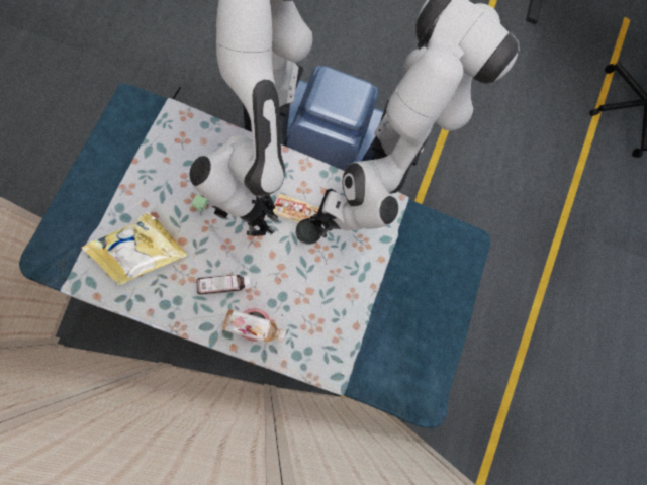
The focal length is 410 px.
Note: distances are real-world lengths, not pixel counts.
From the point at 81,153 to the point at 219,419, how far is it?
94.7 centimetres

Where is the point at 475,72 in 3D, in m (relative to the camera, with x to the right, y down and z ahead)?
(0.310, -0.347, 0.834)

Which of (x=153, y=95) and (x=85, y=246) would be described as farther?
(x=153, y=95)

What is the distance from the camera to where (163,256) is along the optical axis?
4.112 ft

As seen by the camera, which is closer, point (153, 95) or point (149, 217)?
point (149, 217)

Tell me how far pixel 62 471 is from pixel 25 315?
126.4 centimetres

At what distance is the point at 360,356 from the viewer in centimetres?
132.3

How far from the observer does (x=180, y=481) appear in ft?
2.03

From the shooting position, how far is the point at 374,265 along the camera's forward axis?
1393 millimetres

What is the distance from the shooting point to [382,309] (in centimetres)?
136.6

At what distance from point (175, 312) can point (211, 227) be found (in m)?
0.29

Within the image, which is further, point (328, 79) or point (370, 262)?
point (328, 79)

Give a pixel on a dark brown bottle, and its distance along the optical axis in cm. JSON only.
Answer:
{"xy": [209, 285], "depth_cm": 125.1}

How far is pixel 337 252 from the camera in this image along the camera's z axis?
1383mm

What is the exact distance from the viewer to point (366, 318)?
135.1 centimetres

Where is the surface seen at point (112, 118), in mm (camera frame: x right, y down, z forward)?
(-702, -413, 1364)

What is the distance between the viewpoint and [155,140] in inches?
53.92

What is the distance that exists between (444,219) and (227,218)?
0.76m
